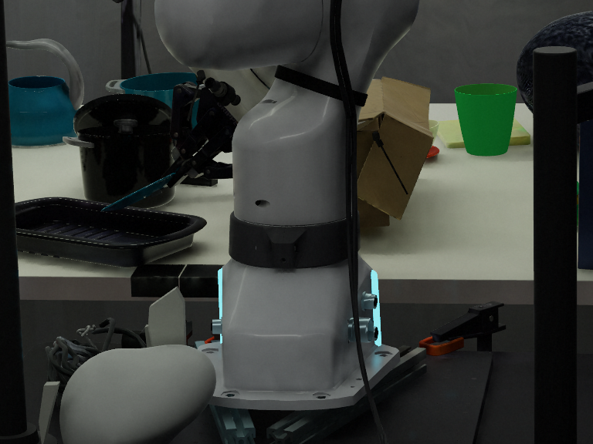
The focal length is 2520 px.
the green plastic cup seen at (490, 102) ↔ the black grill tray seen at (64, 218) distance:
1.9 ft
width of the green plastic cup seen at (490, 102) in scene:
0.2 ft
